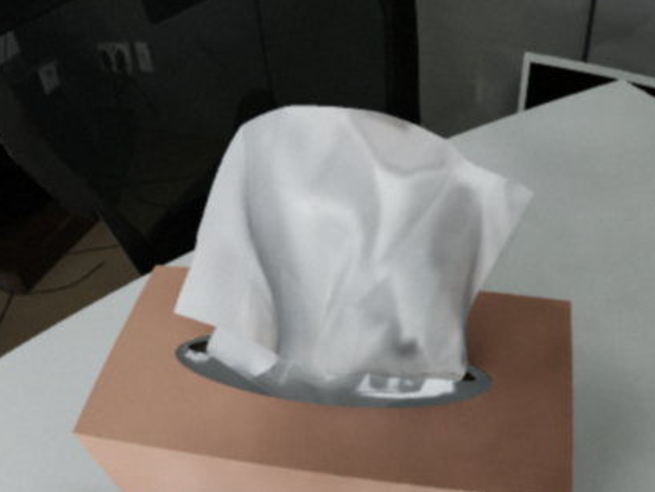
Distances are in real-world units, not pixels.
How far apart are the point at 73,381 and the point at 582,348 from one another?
15.55 inches

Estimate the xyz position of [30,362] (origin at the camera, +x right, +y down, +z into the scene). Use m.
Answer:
(-0.254, 0.086, 0.484)

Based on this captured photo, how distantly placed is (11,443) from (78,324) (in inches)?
4.71

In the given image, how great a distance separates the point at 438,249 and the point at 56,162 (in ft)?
1.347

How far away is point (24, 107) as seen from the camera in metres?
0.502

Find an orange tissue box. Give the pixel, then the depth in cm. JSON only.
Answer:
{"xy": [308, 468], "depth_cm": 25.2}

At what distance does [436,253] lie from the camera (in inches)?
9.83

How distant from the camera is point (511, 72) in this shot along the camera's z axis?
56.55 inches

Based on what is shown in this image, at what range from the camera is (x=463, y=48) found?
1.461m

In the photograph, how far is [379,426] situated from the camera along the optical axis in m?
0.263

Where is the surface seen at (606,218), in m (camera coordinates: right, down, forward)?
(0.254, -0.033, 0.536)

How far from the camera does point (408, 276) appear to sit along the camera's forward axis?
252mm

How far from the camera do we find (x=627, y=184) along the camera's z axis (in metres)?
0.573

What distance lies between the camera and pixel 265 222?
0.862 feet
